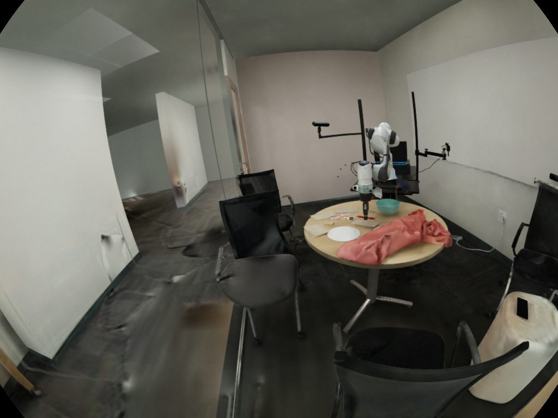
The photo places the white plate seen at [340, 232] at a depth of 1.3 m.
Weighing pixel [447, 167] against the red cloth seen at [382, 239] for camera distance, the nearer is the red cloth seen at [382, 239].
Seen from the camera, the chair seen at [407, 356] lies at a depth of 0.7 m.
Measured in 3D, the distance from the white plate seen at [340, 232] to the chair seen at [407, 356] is 0.8 m.
